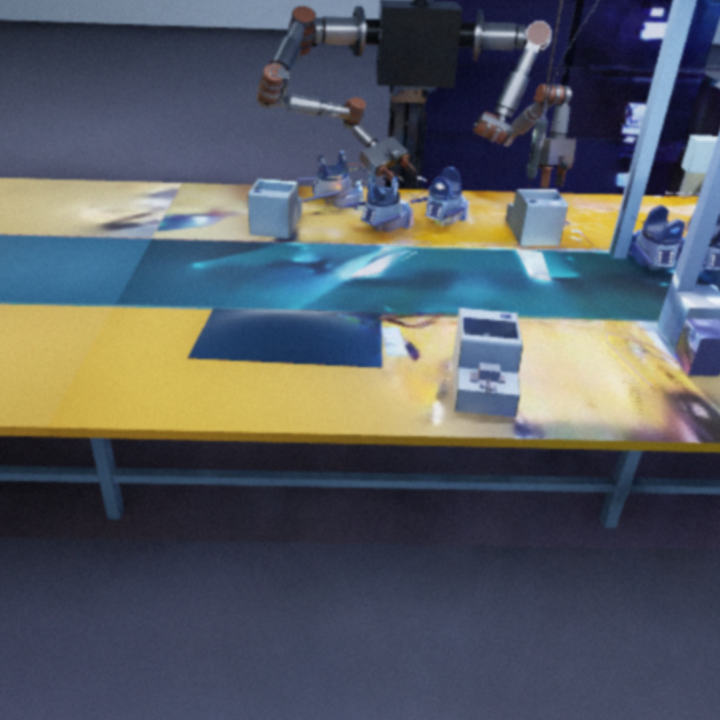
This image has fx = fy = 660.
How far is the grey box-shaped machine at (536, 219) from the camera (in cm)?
212.1
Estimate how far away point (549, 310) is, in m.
1.739
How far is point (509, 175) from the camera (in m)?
3.116
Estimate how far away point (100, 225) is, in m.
2.071
